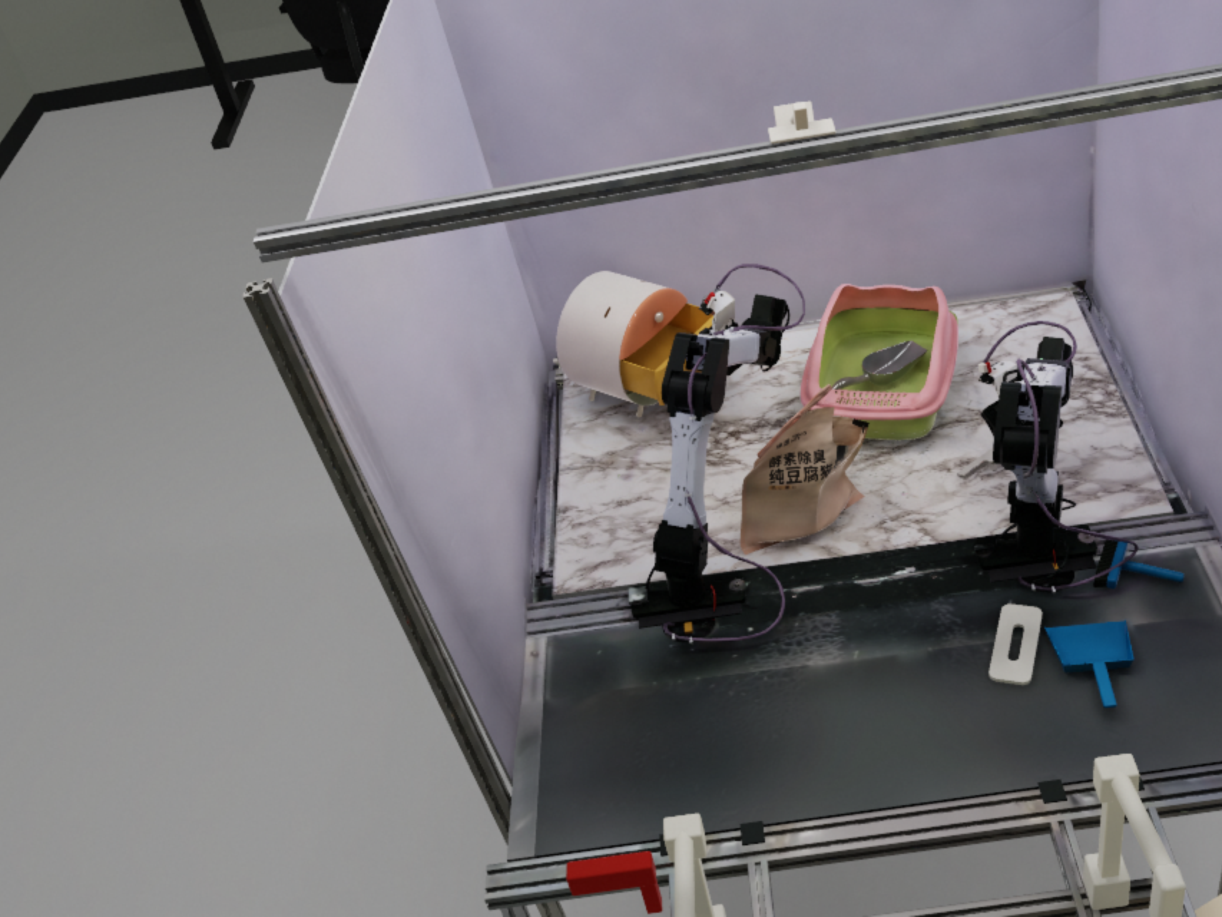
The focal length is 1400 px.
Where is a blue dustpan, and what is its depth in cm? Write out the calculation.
Location: (1100, 638)
Endpoints: (1063, 669), (1131, 662)
Size in pixels = √((1131 - 1063)² + (669 - 662)²) = 68 px
Real size ≈ 10.6 cm
Distance = focal length · real size / size in pixels = 1400 · 10.6 / 68 = 218.2 cm
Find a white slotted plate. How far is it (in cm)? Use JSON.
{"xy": [1002, 668], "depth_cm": 223.7}
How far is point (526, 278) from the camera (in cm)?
298.0
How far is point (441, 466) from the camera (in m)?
2.14
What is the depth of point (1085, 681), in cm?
220.4
